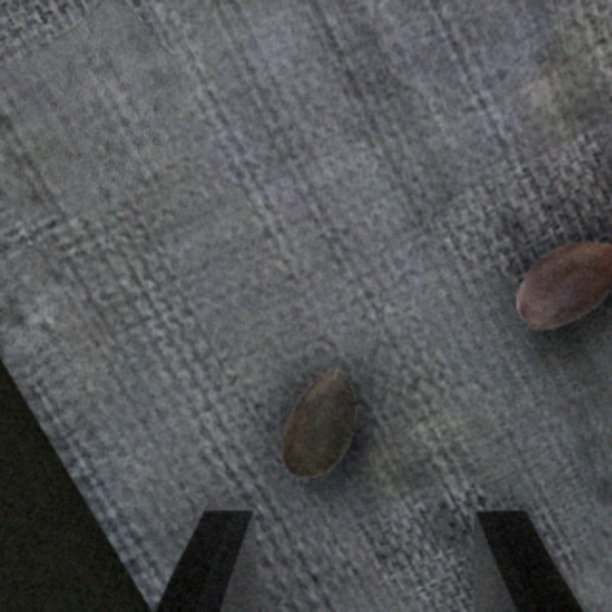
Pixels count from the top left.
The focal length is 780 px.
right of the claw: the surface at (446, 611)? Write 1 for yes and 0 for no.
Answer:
1
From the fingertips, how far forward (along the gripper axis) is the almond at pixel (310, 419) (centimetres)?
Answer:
1.1
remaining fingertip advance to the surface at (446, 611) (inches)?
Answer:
0.7
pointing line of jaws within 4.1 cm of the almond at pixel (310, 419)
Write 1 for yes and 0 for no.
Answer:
1
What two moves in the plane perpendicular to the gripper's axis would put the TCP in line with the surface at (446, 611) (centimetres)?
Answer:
right 1.5 and down 1.6
